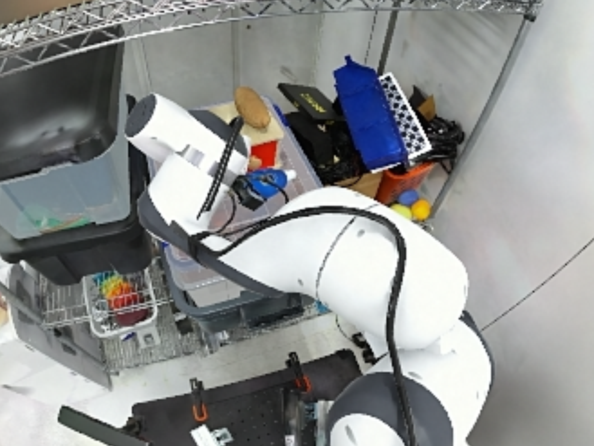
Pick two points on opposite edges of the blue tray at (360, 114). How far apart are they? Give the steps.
Physical size ≈ 13.2 cm
Edge pixels: (346, 123), (389, 107)
Size in pixels = √((389 - 346)² + (123 - 107)²) = 46 px
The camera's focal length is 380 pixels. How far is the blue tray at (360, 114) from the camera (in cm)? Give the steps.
Distance from the camera = focal length · physical size / size in pixels = 380 · 13.2 / 46 = 109.0 cm
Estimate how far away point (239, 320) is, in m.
0.948
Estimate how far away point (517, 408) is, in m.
1.028
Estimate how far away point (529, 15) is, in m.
0.636
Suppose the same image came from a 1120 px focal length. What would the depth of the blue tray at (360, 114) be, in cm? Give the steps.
Distance from the camera = focal length · physical size / size in pixels = 1120 · 13.2 / 46 = 321.4 cm
